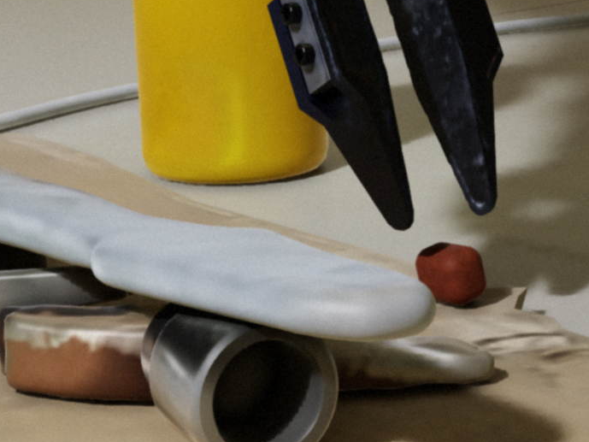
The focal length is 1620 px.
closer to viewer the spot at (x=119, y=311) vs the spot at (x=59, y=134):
spot at (x=119, y=311)
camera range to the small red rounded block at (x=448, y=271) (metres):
0.37
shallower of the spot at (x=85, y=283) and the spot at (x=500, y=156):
spot at (x=85, y=283)
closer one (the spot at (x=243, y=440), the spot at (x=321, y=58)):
spot at (x=243, y=440)
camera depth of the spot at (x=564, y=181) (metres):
0.53
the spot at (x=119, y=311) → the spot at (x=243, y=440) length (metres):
0.05
